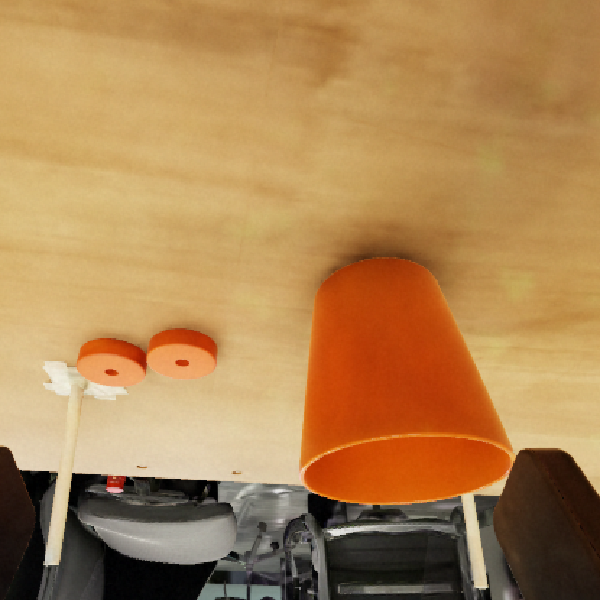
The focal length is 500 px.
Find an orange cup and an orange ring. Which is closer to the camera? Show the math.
Orange cup: at (376, 424), depth ≈ 15.6 cm
Orange ring: at (120, 363), depth ≈ 26.2 cm
Depths: 15.6 < 26.2
Answer: orange cup
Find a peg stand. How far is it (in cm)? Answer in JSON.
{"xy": [57, 373], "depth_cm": 28.6}
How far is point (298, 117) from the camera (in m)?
0.159
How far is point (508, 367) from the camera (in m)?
0.286
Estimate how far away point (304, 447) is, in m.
0.179
